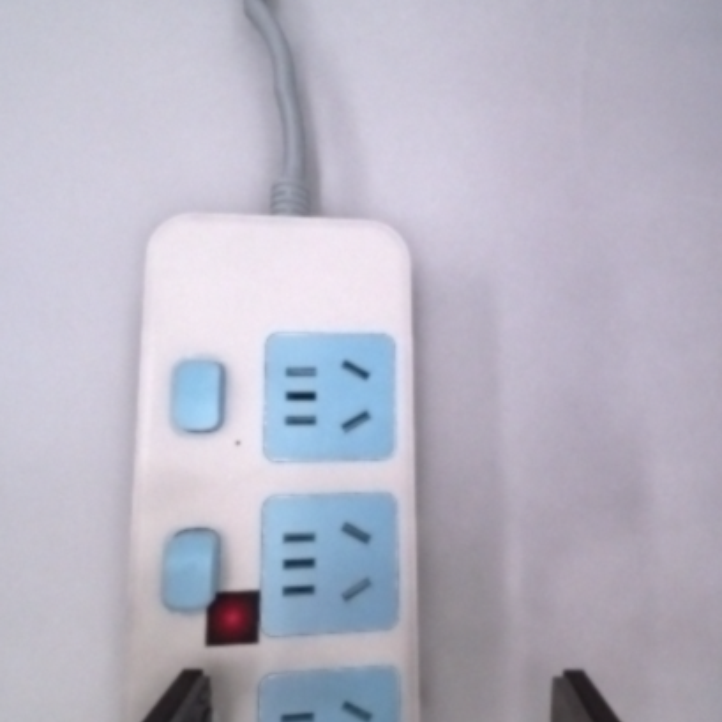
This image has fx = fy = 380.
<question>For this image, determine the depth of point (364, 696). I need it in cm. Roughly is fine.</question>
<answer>8 cm</answer>
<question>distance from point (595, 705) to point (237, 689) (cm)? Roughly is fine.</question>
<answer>8 cm</answer>
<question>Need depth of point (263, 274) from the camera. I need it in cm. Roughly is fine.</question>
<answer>11 cm</answer>
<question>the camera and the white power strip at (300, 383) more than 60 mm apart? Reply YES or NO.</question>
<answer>YES</answer>
